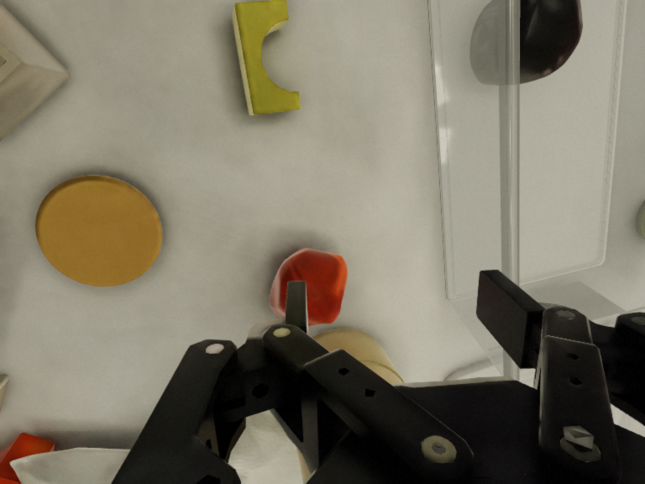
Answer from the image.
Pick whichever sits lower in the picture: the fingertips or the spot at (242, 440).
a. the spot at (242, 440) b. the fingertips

a. the spot at (242, 440)

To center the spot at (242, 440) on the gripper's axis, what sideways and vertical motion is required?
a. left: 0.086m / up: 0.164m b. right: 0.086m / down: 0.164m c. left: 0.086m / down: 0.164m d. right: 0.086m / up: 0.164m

c. left: 0.086m / down: 0.164m

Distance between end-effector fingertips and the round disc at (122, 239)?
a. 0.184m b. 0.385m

a. 0.184m

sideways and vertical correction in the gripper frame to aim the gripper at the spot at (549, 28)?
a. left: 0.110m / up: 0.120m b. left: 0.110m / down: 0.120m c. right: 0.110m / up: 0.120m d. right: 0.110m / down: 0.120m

c. right: 0.110m / up: 0.120m

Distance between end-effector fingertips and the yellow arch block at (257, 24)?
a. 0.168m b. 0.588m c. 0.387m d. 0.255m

a. 0.168m

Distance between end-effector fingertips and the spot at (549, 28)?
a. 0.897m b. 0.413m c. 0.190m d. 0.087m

c. 0.190m

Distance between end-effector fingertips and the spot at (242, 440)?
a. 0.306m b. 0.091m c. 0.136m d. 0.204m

d. 0.204m

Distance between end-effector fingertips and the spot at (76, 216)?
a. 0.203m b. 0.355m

a. 0.203m

